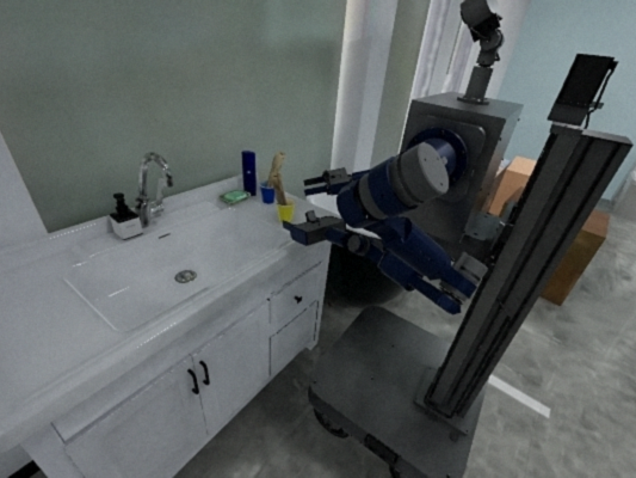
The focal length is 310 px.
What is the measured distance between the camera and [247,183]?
1.304m

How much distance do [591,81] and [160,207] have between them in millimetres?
1166

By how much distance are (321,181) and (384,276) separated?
0.592 meters

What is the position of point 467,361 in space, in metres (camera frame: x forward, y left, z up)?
(0.897, -0.441, -0.361)

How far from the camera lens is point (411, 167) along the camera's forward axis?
392mm

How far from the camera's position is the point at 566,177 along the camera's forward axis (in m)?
0.581

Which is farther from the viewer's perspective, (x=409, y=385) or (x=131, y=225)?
(x=409, y=385)

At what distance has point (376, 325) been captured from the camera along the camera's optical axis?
1326 mm

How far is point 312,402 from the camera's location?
1.118 m

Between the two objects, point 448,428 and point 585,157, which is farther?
point 448,428

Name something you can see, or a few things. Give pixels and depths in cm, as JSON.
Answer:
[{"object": "chrome tap", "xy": [141, 203], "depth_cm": 99.6}, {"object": "dark blue container", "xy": [248, 177], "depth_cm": 128.9}, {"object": "soap dispenser", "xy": [125, 231], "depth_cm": 96.9}, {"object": "white vanity cabinet", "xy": [282, 314], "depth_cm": 117.7}]

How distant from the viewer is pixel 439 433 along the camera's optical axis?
97.0 centimetres

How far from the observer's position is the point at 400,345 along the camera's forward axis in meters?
1.244

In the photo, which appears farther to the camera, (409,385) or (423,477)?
(409,385)

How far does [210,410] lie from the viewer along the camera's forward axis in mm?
1027

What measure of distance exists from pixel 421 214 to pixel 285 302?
25.94 inches

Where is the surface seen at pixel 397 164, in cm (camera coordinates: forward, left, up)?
(41.0, -10.7, 10.0)

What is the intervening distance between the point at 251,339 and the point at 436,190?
870 mm
